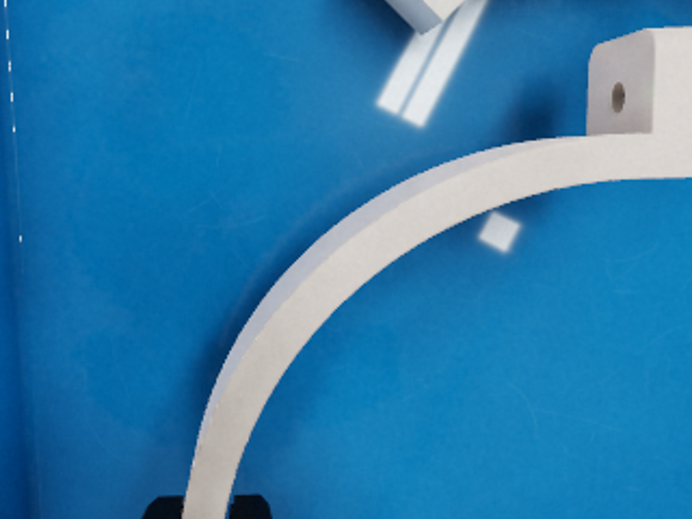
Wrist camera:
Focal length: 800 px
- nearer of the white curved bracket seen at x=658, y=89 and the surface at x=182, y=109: white curved bracket seen at x=658, y=89
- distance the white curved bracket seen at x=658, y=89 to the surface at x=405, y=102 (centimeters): 6
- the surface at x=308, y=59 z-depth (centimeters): 18
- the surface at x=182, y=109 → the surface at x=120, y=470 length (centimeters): 9
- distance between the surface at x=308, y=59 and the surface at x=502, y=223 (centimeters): 6
